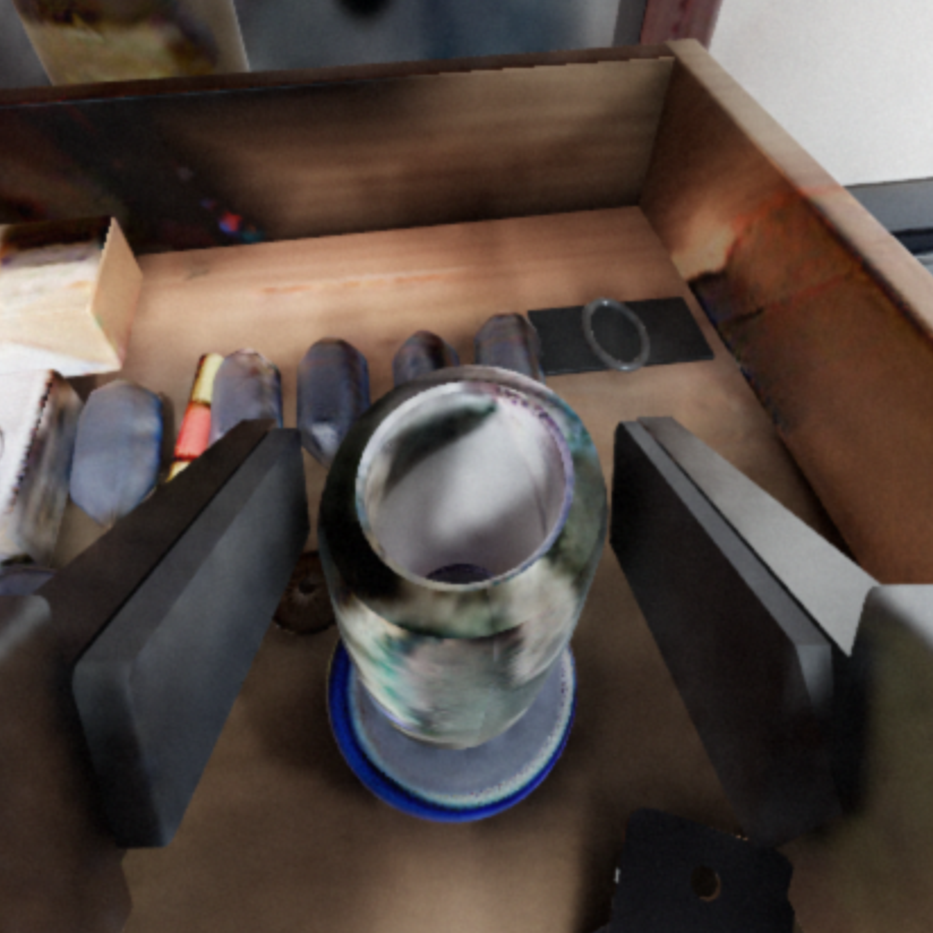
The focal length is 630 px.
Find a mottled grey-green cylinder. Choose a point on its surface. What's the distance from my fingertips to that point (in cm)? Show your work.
Where the fingertips would meet: at (458, 480), depth ~ 7.7 cm
Mottled grey-green cylinder: at (440, 651), depth ~ 5.9 cm
Ahead = object depth - fingertip depth = 5.9 - 7.7 = -1.8 cm
Right of the fingertips ~ -0.1 cm
Down from the fingertips ~ 1.5 cm
Distance = sqrt(ahead**2 + right**2 + down**2) = sqrt((-1.8)**2 + (-0.1)**2 + 1.5**2) = 2.3 cm
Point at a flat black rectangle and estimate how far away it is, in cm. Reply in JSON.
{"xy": [589, 340], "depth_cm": 18.0}
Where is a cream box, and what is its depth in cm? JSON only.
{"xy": [39, 313], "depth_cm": 15.9}
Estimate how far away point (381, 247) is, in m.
0.214
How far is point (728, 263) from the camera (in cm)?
17.8
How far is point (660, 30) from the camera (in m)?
0.263
